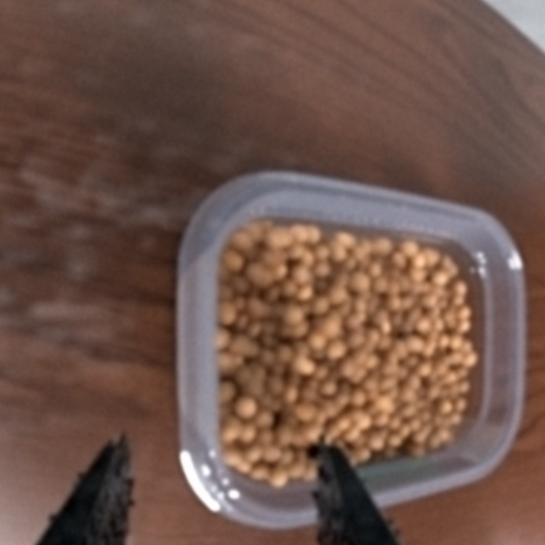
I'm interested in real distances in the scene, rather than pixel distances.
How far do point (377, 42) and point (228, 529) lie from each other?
28.4cm

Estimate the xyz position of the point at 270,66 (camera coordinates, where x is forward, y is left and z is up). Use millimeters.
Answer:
(243, 0, 107)

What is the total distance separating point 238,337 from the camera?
6.09 inches

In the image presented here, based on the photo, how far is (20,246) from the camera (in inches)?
7.12

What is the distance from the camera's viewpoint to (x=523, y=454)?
1.029ft

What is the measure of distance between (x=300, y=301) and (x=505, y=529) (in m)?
0.27

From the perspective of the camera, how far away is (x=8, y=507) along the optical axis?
16.5cm

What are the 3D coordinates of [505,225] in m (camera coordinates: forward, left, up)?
(0.319, -0.161, 0.036)

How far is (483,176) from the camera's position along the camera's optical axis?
0.31 m

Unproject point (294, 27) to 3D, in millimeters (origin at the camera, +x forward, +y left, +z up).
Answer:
(254, -14, 136)

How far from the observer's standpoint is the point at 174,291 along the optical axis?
20.9cm

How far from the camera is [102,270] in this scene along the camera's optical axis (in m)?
0.20

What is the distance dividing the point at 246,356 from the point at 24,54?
0.16m

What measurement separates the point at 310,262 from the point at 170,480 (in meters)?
0.11

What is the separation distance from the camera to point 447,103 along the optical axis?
304mm

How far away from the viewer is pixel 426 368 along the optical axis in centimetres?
19.6
